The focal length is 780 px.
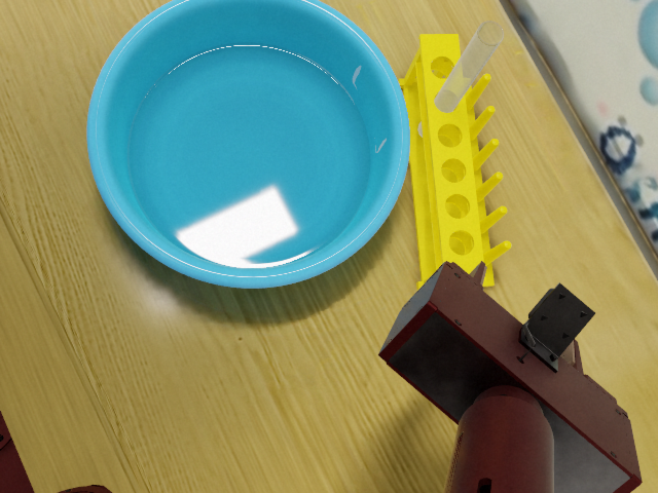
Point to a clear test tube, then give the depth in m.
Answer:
(479, 57), 0.581 m

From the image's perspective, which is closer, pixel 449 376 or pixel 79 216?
pixel 449 376

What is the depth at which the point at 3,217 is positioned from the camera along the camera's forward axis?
0.701m

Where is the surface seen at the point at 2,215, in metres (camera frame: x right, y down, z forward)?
(-0.292, -0.028, 0.701)

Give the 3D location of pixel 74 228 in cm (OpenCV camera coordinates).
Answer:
(-22.9, -1.6, 70.6)

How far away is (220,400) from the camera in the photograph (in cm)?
68.8

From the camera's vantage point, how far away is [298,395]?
0.696 meters

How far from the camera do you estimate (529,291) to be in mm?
742

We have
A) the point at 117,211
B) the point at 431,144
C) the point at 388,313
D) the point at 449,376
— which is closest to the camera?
the point at 449,376

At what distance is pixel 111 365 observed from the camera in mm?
683

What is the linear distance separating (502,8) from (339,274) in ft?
1.079

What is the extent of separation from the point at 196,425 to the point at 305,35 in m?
0.363

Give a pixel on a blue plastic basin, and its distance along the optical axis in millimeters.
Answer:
[298,140], 729 millimeters

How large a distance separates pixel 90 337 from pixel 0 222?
0.133 meters

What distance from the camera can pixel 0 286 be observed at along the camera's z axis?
687 mm

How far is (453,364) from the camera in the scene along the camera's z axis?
405 mm

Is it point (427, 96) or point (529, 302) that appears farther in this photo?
point (529, 302)

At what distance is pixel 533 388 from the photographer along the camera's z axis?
398 millimetres

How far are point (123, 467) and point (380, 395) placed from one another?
231 millimetres
